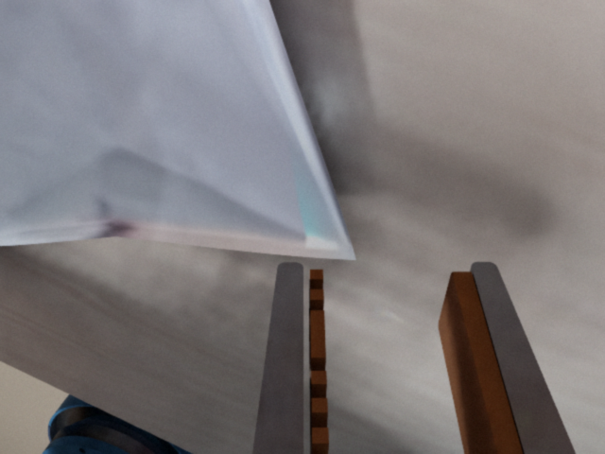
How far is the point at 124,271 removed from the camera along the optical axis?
29.0cm

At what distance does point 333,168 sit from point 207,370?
0.145m

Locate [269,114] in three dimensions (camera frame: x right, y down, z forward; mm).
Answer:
(-11, -39, 203)

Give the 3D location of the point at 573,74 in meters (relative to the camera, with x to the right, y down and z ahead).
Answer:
(0.086, -0.048, 0.186)

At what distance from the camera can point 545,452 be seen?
69mm

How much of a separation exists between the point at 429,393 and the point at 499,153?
0.419ft

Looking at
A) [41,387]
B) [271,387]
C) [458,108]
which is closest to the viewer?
[271,387]

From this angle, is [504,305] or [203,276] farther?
[203,276]

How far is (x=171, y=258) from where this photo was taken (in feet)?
0.906

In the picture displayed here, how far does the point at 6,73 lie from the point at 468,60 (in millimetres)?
180

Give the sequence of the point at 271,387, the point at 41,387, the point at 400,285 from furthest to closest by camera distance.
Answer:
1. the point at 41,387
2. the point at 400,285
3. the point at 271,387

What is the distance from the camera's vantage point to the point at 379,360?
276 millimetres

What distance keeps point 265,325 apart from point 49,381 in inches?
6.42

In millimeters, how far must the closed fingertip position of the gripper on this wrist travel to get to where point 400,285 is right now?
156

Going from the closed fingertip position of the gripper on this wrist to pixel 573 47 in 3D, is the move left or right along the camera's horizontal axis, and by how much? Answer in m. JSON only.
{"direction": "right", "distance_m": 0.071}

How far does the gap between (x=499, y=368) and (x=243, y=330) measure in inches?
8.69

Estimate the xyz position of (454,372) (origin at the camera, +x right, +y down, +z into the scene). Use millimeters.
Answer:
(23, 22, 90)

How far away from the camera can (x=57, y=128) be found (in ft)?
0.802

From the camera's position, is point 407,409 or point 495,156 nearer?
point 495,156

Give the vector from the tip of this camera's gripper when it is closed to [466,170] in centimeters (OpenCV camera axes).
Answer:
(4.6, -3.2, 11.7)

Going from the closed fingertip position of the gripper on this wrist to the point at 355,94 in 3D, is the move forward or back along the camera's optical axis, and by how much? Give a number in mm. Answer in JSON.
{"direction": "forward", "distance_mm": 112}

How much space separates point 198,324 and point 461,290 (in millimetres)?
225

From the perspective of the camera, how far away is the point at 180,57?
20.7 cm

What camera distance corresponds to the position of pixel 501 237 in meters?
0.224

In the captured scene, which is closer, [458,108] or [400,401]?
[458,108]

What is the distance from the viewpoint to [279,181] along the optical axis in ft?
0.697

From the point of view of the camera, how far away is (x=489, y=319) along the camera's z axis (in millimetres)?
84
